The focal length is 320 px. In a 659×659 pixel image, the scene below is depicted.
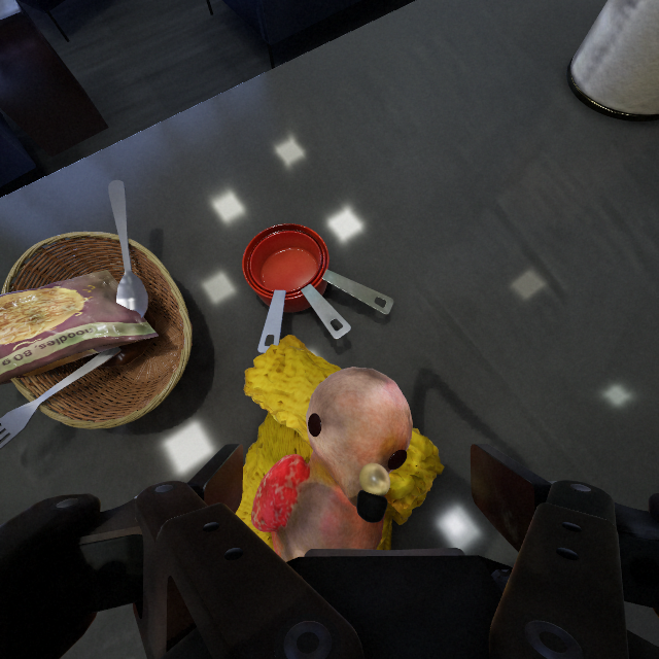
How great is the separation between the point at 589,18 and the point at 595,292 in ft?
1.67

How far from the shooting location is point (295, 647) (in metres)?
0.03

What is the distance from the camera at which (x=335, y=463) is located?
7.74 inches

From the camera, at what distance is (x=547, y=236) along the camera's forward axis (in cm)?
38.8

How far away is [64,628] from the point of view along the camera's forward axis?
0.208ft

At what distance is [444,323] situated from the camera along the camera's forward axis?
0.36m

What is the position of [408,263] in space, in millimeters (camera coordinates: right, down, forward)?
(96, -81, 384)

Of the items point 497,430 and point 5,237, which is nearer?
point 497,430

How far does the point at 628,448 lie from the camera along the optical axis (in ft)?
1.01

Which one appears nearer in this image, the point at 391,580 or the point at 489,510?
the point at 391,580

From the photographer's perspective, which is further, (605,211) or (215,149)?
(215,149)

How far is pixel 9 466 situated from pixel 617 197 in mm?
765

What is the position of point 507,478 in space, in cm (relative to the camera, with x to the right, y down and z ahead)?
(5.3, 4.5, 9.5)

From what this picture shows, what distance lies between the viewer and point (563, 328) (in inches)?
13.72

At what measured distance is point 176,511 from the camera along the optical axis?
0.215 ft

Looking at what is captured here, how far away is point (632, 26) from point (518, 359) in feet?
1.39

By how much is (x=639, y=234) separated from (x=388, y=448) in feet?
1.42
